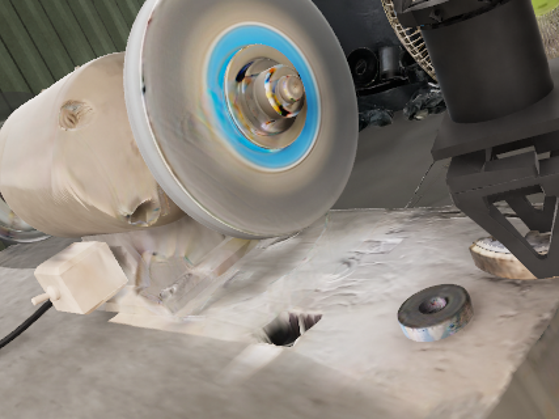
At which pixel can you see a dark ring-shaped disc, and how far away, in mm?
(427, 307), 395 mm

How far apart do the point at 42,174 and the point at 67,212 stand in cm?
4.2

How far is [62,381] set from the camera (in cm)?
56.8

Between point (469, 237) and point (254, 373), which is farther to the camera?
point (469, 237)

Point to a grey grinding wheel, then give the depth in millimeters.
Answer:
(212, 101), 426 millimeters

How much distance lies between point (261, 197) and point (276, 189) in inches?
0.64

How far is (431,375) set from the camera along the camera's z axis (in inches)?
13.58

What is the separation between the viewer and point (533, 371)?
32.5 cm

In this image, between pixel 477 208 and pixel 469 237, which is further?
pixel 469 237

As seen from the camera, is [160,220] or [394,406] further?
[160,220]

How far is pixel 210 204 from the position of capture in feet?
1.369

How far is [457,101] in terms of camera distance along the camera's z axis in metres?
0.331

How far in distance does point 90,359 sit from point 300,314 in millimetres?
222

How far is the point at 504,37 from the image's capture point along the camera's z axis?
1.000 feet

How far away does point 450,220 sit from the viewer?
52.1cm

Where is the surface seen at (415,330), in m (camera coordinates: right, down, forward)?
(0.081, 0.072, 0.372)

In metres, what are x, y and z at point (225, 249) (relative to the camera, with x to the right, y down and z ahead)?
(-0.055, 0.041, 0.651)

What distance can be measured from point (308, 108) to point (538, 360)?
0.828ft

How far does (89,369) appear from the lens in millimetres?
563
